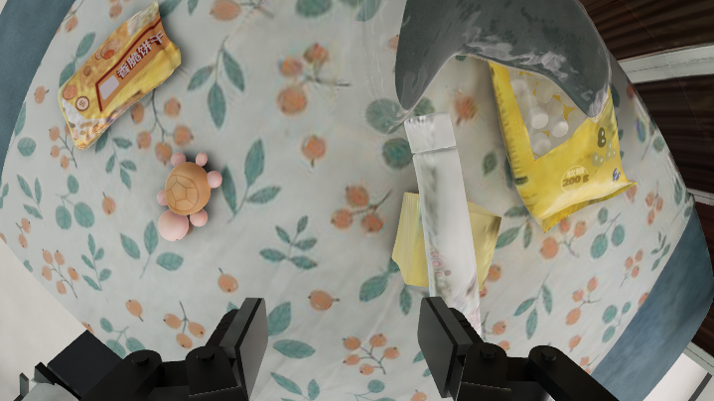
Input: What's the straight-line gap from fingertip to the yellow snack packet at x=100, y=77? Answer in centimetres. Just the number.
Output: 33.4
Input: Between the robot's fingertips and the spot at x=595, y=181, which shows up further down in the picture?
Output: the robot's fingertips
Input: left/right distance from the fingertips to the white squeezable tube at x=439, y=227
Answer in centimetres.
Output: right: 6.7
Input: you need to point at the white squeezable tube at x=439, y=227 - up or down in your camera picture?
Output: up
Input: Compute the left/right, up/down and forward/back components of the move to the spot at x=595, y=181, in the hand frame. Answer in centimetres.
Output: right: 26.6, up: 4.7 and forward: 14.9
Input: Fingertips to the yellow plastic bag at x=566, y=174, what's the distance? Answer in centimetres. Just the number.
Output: 27.2
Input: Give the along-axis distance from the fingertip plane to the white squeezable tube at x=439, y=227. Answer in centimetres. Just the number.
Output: 9.2
